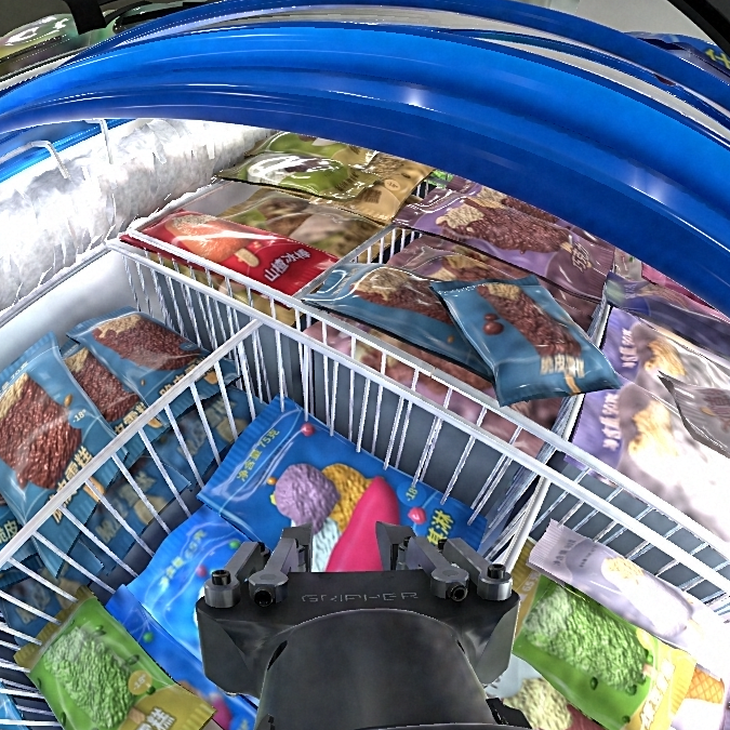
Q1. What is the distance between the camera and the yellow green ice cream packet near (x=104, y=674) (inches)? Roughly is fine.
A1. around 6 inches

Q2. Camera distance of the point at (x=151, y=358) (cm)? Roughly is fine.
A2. around 31 centimetres

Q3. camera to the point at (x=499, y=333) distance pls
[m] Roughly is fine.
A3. around 0.20 metres

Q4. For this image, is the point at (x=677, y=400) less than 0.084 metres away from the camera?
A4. no

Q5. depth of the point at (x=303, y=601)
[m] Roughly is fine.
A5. around 0.11 metres

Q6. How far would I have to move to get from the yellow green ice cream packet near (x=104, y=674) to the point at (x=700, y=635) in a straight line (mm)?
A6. around 317 millimetres

